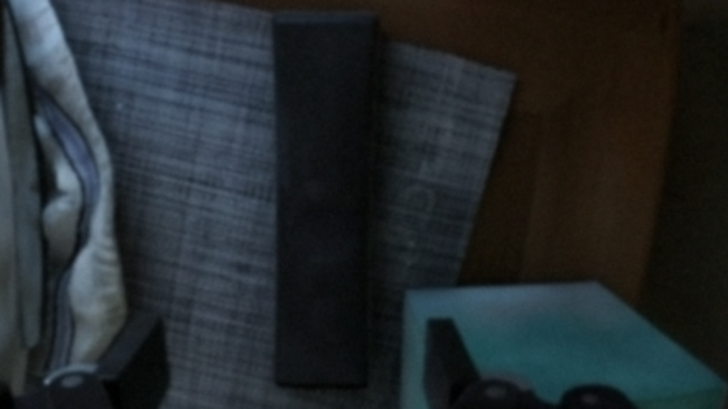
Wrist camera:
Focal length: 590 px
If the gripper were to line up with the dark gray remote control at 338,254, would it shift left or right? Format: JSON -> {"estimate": "right"}
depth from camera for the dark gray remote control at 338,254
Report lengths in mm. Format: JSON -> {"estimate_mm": 285}
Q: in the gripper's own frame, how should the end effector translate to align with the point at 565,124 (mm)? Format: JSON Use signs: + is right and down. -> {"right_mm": 136, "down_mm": -54}
